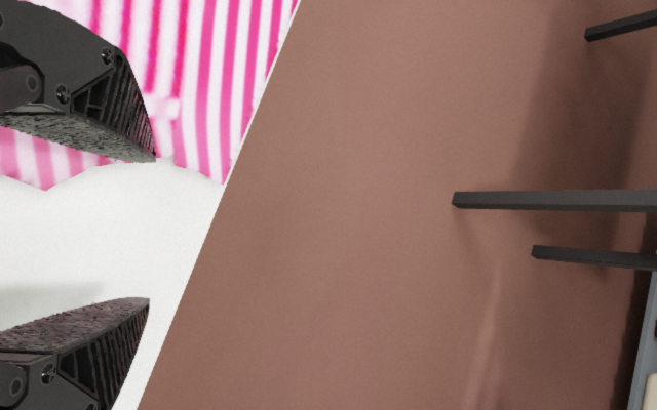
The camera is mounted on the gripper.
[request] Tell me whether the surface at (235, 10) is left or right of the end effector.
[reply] Hmm, right.
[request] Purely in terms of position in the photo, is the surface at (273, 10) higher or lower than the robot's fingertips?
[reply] In the photo, the surface at (273, 10) appears higher than the robot's fingertips.
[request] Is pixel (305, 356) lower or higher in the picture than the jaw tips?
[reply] Pixel (305, 356) is lower in the picture.
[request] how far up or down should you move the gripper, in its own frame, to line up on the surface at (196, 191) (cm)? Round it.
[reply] Go 2 centimeters up.
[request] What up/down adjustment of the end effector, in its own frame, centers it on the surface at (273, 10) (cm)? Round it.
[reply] Move the gripper 12 centimeters up.
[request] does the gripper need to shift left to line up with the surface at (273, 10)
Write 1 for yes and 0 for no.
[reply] 0
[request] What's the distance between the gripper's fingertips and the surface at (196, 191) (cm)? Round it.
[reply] About 5 centimeters.
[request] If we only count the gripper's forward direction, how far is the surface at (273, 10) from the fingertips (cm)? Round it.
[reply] About 7 centimeters along the axis.
